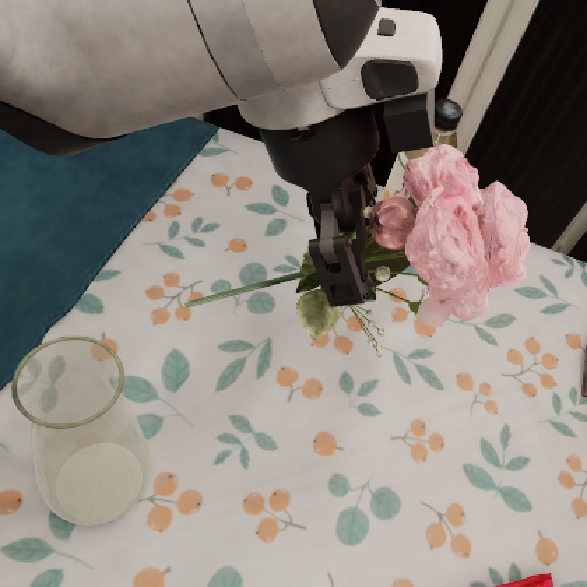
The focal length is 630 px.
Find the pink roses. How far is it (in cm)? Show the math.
Location: (491, 245)
Edges: (386, 198), (489, 291)
Apparent span = sqrt((489 - 386)^2 + (291 - 198)^2) = 139 px
Actual span: about 10.0 cm
Depth = focal length * actual span / apparent span = 630 * 10.0 / 139 = 45.3 cm
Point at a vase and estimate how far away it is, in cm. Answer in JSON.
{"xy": [80, 412], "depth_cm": 53.8}
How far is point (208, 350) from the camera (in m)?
0.667
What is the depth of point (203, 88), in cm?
26.1
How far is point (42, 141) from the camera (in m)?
0.270
